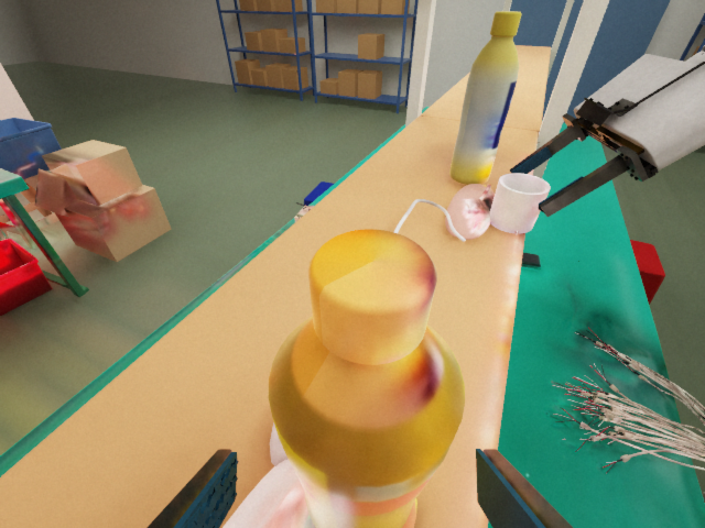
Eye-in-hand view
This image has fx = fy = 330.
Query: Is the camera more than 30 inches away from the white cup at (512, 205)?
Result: No.
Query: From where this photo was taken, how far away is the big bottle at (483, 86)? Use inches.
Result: 18.5 inches.
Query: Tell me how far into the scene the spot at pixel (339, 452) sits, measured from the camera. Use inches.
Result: 3.6 inches.
